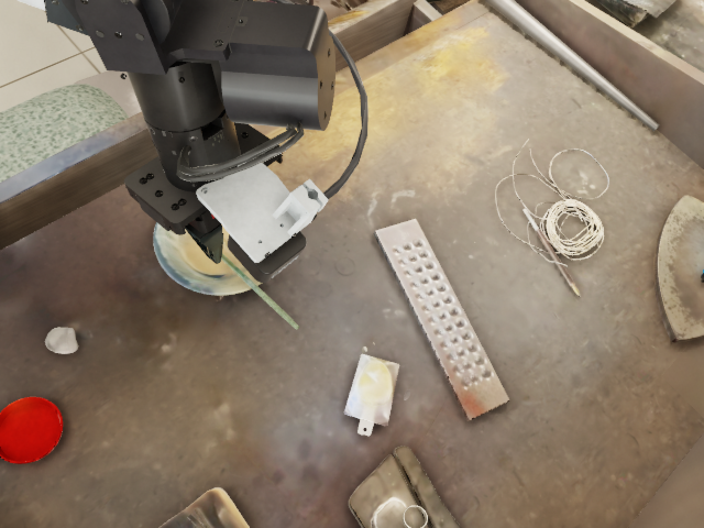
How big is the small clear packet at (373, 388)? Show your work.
Actual size ≈ 6.9 cm
Opposite edges: (361, 434), (381, 359)
Apparent size = √((381 - 361)² + (434 - 359)²) = 78 px
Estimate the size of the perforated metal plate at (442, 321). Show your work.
Actual size ≈ 20.3 cm
Opposite edges: (395, 224), (488, 411)
Apparent size = √((488 - 395)² + (411 - 224)²) = 209 px
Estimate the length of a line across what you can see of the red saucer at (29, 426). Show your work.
Actual size ≈ 5.0 cm
Opposite edges: (31, 397), (31, 461)
Apparent size = 461 - 397 = 64 px
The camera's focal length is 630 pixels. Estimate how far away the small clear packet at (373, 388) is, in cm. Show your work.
Distance = focal length × actual size / apparent size = 630 × 6.9 / 78 = 55.7 cm
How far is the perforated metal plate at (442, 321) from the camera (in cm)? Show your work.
Distance = focal length × actual size / apparent size = 630 × 20.3 / 209 = 61.2 cm
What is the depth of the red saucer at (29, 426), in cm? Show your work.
Distance = focal length × actual size / apparent size = 630 × 5.0 / 64 = 49.2 cm
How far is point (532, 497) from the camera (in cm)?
53.9
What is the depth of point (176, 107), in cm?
38.6
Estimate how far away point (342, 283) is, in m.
0.605
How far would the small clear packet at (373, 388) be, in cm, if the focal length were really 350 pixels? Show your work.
Distance = focal length × actual size / apparent size = 350 × 6.9 / 78 = 31.0 cm
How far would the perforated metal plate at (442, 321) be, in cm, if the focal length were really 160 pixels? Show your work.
Distance = focal length × actual size / apparent size = 160 × 20.3 / 209 = 15.5 cm
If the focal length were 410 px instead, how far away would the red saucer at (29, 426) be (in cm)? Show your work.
Distance = focal length × actual size / apparent size = 410 × 5.0 / 64 = 32.0 cm
